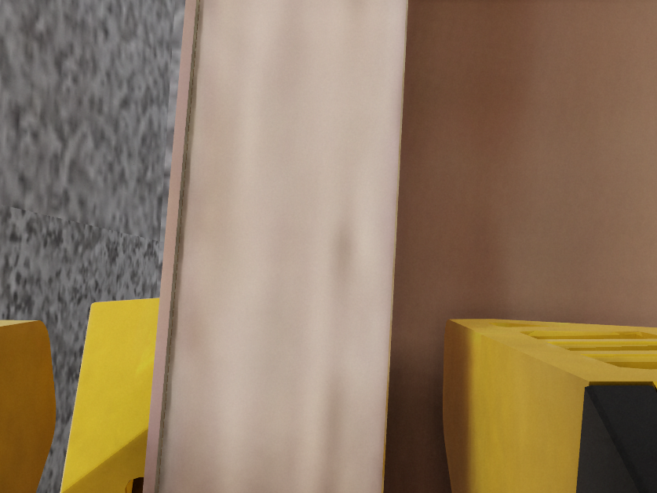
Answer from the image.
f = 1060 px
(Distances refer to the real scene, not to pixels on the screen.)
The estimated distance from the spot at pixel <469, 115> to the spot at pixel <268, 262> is 2.4 inches.
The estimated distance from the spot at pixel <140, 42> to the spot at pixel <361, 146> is 23.6 inches.
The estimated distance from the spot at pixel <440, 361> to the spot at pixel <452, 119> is 1.3 inches.
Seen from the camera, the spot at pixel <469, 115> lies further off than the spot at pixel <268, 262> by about 2.0 inches.
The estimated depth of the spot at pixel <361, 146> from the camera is 3.8 inches.
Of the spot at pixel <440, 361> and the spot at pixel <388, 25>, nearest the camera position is the spot at pixel <388, 25>.
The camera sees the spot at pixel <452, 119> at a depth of 5.8 inches.
